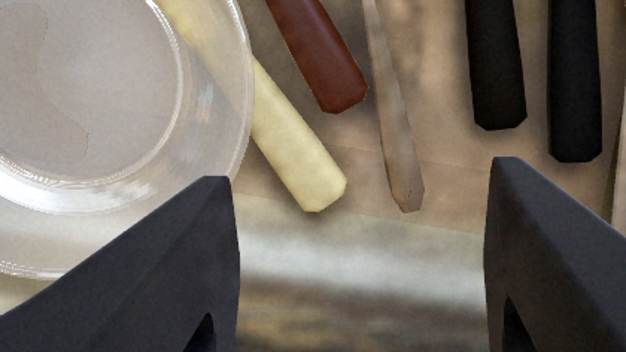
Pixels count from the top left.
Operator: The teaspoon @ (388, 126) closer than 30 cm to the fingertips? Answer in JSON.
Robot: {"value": true}
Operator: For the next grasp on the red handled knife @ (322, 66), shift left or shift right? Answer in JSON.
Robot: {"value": "left"}
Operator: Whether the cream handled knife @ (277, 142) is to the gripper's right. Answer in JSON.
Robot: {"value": false}
